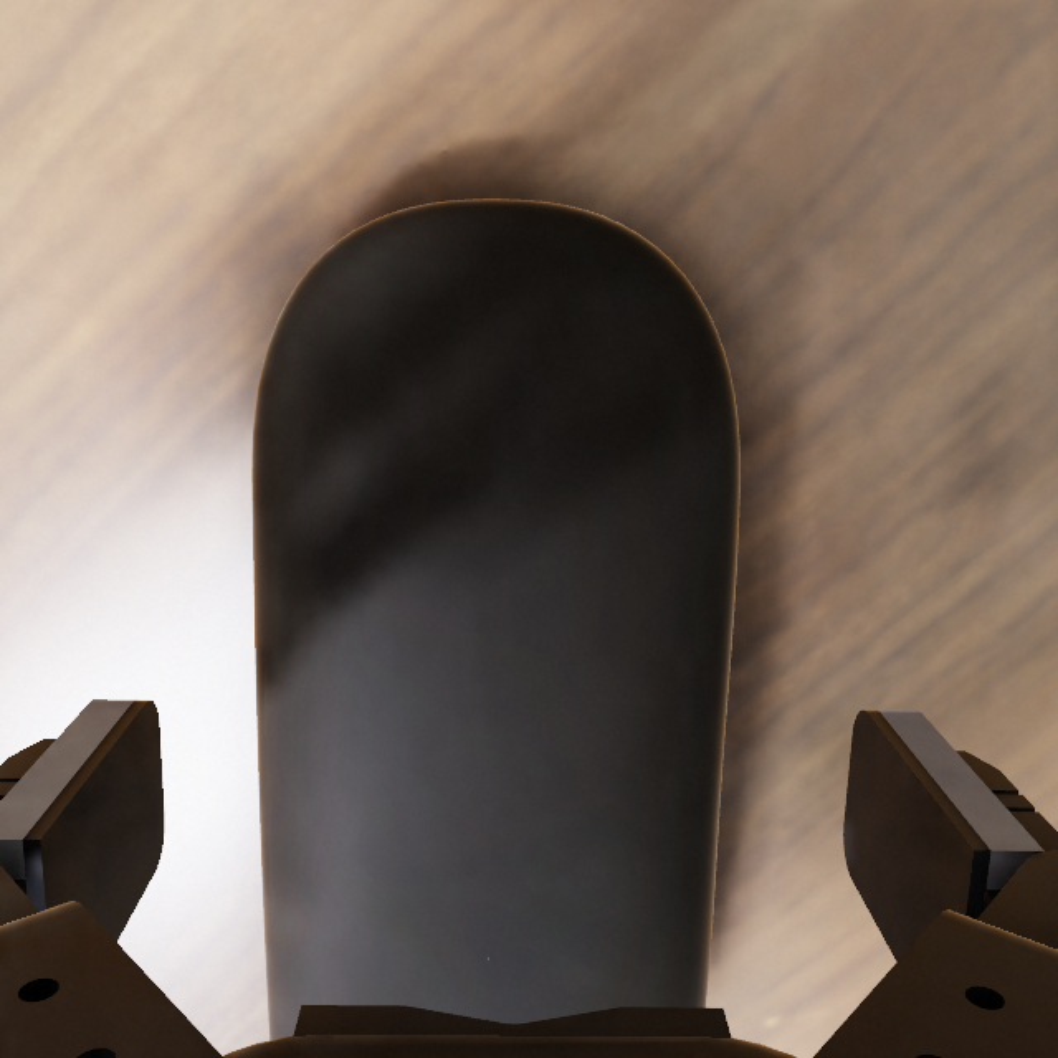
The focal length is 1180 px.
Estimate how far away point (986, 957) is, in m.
0.082
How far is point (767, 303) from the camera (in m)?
0.185
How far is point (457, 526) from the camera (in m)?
0.156
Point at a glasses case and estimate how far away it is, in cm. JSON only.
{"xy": [405, 442], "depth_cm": 15.5}
